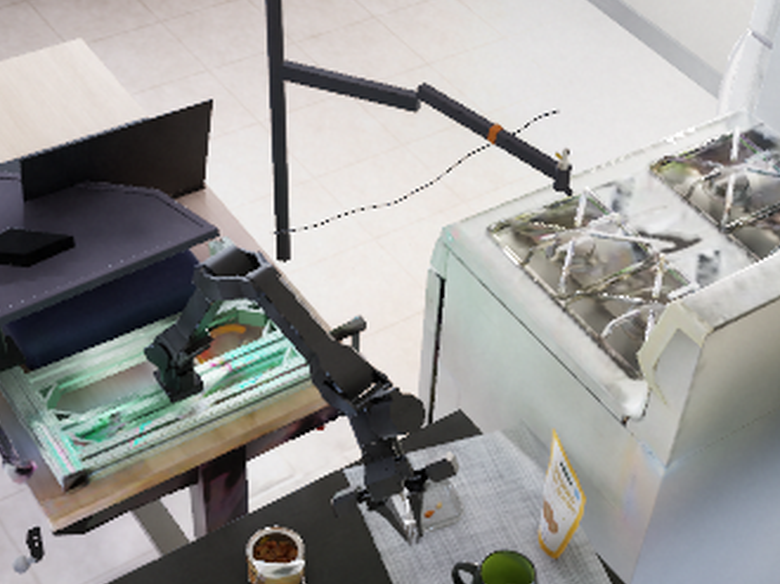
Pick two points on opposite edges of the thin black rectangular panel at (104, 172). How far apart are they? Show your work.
Actual size ≈ 36.0 cm
Edges: (23, 196), (207, 144)
Size in the image = √((207 − 23)² + (196 − 144)²) = 191 px
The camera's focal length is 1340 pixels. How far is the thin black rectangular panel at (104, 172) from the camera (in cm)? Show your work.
Depth = focal length × actual size / size in the image = 1340 × 36.0 / 191 = 252.6 cm
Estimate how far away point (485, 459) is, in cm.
226.9
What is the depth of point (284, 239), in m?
2.51
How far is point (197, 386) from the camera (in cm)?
225.2
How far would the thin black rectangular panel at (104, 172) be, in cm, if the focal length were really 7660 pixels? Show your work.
Depth = focal length × actual size / size in the image = 7660 × 36.0 / 191 = 1443.8 cm
